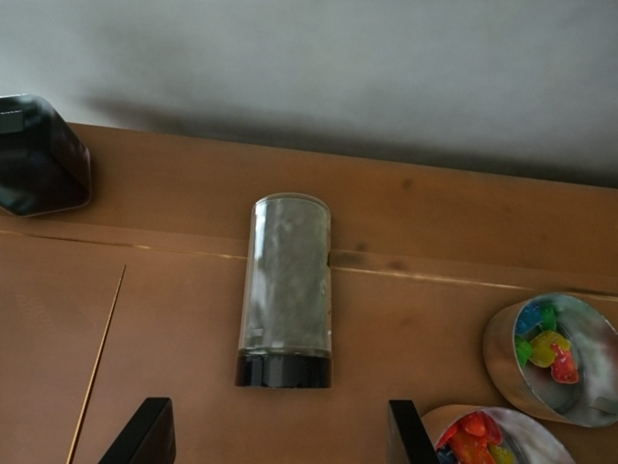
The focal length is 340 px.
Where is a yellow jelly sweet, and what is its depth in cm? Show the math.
Position in the image: (539, 356)
Edge pixels: (531, 361), (561, 335)
Span in the image = √((561 - 531)² + (361 - 335)²) = 40 px
Physical span ≈ 2.3 cm
Distance from the camera = focal length × physical span / span in the image = 340 × 2.3 / 40 = 19.5 cm
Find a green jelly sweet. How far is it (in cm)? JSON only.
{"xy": [547, 316], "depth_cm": 18.7}
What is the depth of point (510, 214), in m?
0.232
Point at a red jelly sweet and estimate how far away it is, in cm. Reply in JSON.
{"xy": [563, 370], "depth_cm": 17.9}
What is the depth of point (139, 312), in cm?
18.0
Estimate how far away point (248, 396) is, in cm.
16.9
